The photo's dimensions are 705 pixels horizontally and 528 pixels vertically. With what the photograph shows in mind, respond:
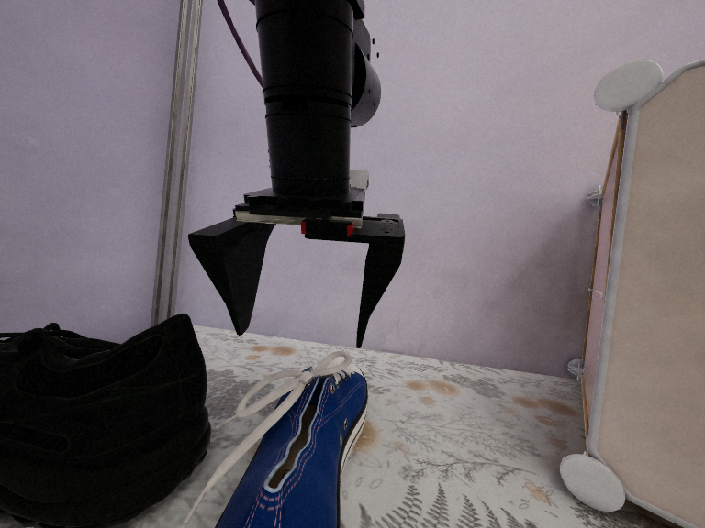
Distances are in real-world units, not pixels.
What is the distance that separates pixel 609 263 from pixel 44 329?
1.423 feet

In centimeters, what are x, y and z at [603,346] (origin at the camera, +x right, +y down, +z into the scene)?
(19.0, 6.2, 19.1)

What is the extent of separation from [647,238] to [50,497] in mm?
404

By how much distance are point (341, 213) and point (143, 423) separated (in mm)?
172

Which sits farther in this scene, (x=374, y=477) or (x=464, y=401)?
(x=464, y=401)

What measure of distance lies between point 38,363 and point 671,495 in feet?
1.399

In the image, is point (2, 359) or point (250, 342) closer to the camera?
point (2, 359)

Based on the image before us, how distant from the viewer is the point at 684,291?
0.167 m

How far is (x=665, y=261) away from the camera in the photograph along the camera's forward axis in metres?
0.173

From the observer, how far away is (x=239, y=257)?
18.3 centimetres

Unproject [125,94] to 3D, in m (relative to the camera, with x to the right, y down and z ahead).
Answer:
(-0.376, -0.280, 0.417)

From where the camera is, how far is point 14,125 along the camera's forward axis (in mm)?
299

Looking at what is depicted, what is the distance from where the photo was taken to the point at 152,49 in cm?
45.5

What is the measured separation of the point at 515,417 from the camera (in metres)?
0.301

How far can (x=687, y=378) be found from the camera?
0.165 metres

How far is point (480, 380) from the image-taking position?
0.393 metres

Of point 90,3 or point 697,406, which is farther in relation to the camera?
point 90,3
